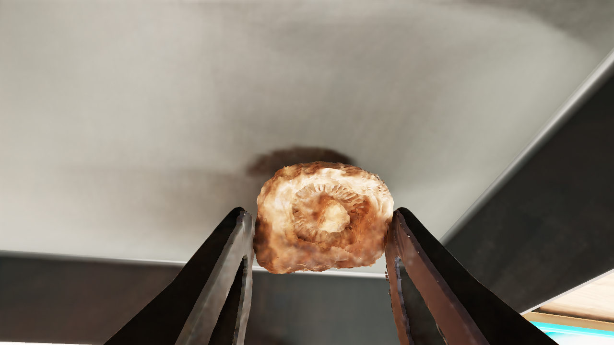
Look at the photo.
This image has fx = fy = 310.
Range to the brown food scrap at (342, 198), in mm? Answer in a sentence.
From the look of it, the brown food scrap at (342, 198) is 100 millimetres from the camera.
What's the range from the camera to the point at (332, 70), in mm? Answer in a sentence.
The range from the camera to the point at (332, 70) is 86 millimetres.
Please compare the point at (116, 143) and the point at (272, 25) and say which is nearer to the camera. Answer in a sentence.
In this photo, of the point at (116, 143) and the point at (272, 25), the one closer to the camera is the point at (272, 25).
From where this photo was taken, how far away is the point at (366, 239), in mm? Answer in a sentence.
The photo places the point at (366, 239) at a depth of 91 millimetres.
